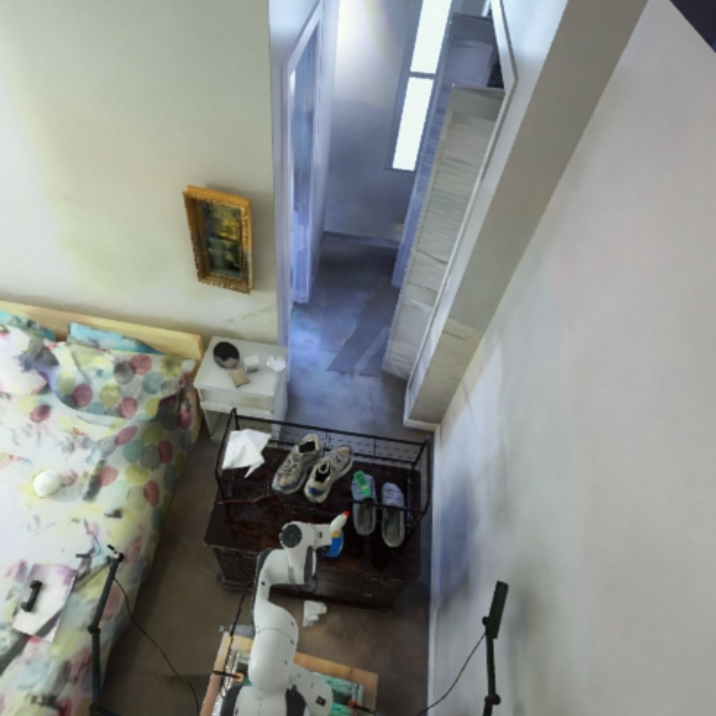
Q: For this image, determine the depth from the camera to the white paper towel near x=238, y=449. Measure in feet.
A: 6.2 feet
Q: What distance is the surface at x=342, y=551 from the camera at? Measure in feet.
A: 6.7 feet
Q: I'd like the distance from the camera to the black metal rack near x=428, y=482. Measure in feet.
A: 6.0 feet
